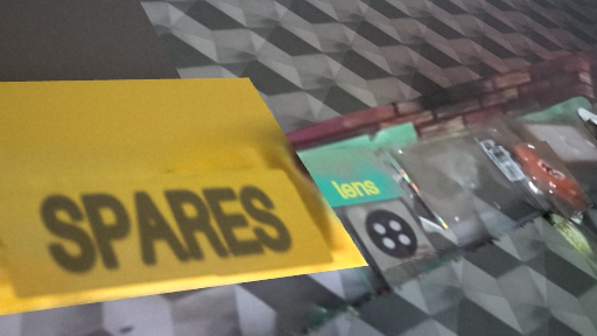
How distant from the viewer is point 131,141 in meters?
0.200

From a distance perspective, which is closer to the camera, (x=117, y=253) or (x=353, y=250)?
(x=117, y=253)

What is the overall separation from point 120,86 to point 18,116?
0.035 m

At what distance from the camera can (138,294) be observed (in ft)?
0.542

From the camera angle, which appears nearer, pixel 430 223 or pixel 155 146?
pixel 155 146

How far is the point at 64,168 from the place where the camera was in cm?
18.3

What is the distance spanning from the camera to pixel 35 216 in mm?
169

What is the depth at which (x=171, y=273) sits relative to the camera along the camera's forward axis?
17.3 cm

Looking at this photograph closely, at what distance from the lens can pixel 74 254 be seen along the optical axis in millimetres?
166

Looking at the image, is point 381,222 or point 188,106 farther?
point 381,222

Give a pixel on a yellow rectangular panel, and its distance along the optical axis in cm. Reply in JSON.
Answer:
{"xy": [69, 195], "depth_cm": 17.7}

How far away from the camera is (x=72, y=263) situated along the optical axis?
0.164 metres

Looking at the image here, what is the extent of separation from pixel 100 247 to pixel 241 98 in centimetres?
8.4

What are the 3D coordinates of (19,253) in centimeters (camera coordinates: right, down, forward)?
(-6.5, 2.0, 16.0)

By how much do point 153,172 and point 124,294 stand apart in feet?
0.140

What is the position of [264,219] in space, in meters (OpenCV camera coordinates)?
(-0.010, 0.015, 0.200)

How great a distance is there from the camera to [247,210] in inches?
7.87
